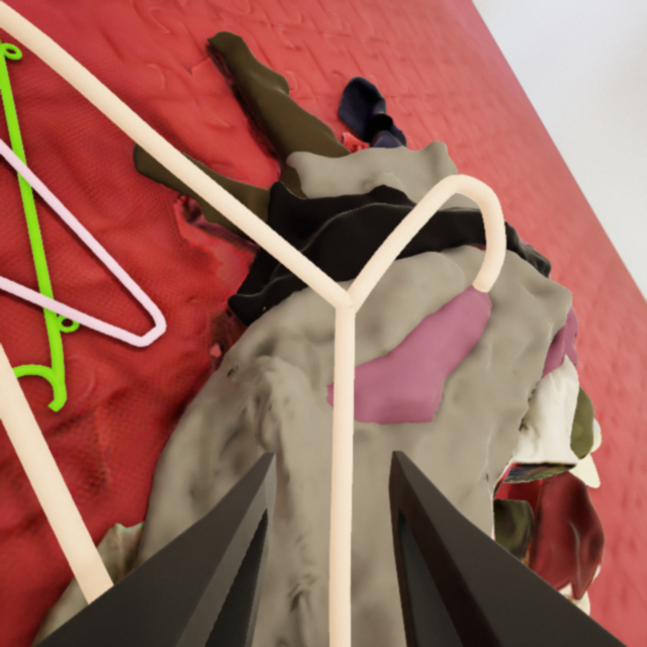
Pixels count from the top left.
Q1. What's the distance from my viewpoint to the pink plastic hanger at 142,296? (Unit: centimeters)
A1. It's roughly 32.9 centimeters from the lens.

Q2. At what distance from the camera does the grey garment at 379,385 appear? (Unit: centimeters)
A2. It's about 30.5 centimeters away.

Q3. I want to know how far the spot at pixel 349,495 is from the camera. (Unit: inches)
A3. Around 5.9 inches.

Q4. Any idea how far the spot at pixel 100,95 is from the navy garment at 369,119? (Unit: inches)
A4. roughly 22.6 inches

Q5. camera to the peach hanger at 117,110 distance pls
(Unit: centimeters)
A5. Close to 14.4 centimeters.

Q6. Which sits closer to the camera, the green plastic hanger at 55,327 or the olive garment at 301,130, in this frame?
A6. The green plastic hanger, by the look of it.

